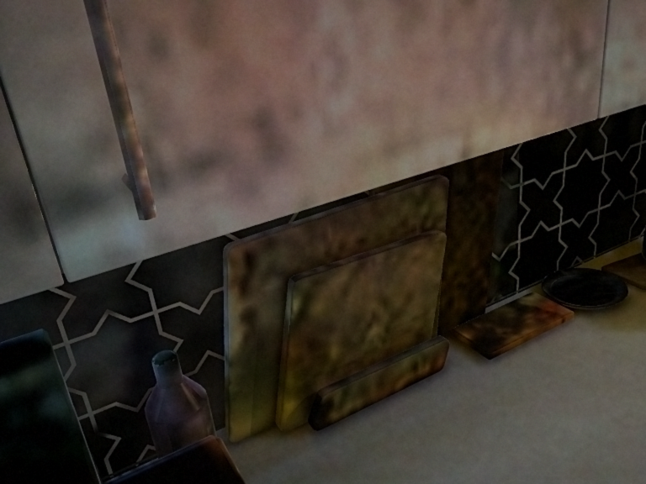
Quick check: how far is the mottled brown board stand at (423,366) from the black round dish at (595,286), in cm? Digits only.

41

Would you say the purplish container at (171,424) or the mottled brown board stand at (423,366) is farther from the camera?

mottled brown board stand

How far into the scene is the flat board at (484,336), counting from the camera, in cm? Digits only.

98

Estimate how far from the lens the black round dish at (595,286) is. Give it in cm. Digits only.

109

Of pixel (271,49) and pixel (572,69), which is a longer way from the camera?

pixel (572,69)

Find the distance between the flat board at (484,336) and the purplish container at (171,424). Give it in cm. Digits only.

53

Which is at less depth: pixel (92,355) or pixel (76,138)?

pixel (76,138)

